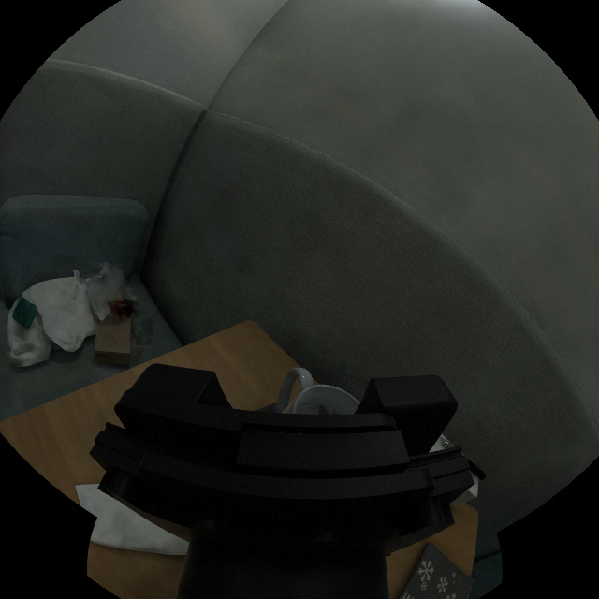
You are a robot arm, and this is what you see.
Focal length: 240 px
If we only count the gripper's forward direction, how far is point (378, 296) from the fingertips? Reply in plain English.
Approximately 27.7 cm.

How far does the camera sit from point (308, 365)? Reply in plain English.
50.8 cm, roughly.

Does the TCP fall short of point (285, 330) after 20 cm along its heading? (Y/N)
Y

Check whether point (285, 330) lies right of the TCP. (Y/N)
N

